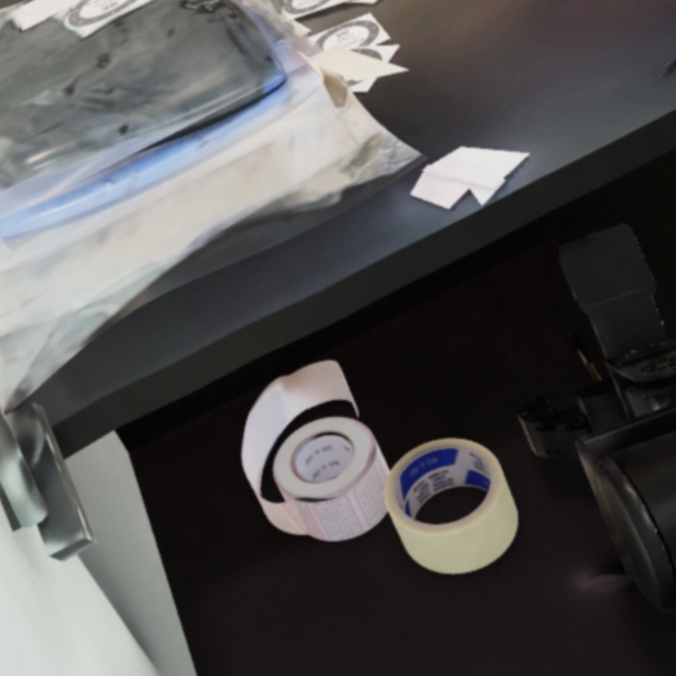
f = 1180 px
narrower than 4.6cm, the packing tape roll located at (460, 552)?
no
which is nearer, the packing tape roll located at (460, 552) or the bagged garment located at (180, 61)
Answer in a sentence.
Pretty sure it's the bagged garment.
